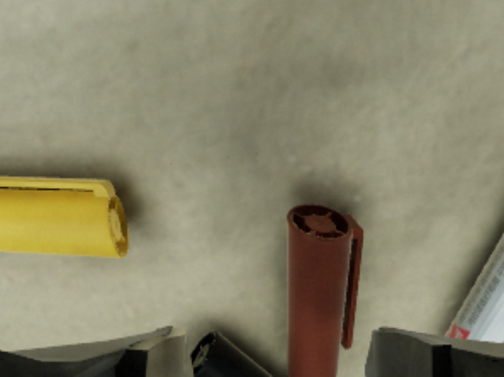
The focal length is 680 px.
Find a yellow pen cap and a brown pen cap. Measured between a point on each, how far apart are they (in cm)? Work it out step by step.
Yellow pen cap: pixel (50, 226), depth ≈ 11.8 cm
Brown pen cap: pixel (328, 309), depth ≈ 12.8 cm
Difference in the image plane ≈ 5.2 cm
Depth difference = 12.8 - 11.8 = 1.0 cm
Distance = √(difference in the image plane² + depth difference²) = √(5.2² + 1.0²) = 5.3 cm
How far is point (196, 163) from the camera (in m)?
0.12
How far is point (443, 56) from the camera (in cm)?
11.0
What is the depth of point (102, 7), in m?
0.11
